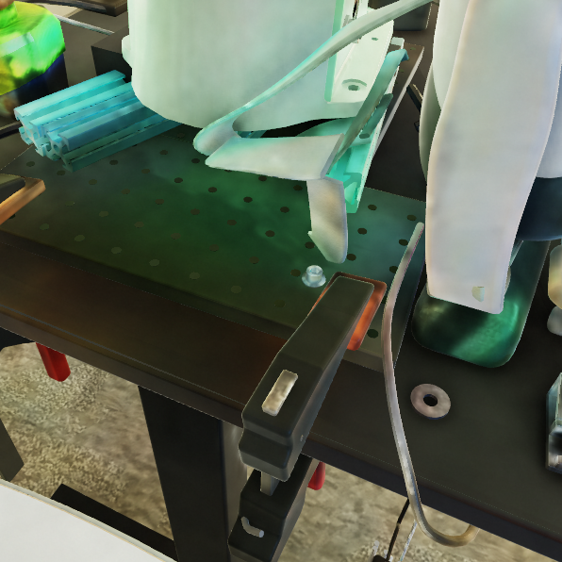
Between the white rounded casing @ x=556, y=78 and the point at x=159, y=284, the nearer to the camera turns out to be the white rounded casing @ x=556, y=78.
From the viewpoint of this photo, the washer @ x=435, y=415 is 27.0 cm away.
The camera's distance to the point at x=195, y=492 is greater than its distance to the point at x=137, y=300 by 24.0 cm.
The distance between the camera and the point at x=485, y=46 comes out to 16.8 cm.
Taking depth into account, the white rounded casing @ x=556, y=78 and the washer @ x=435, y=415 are 16.2 cm apart.
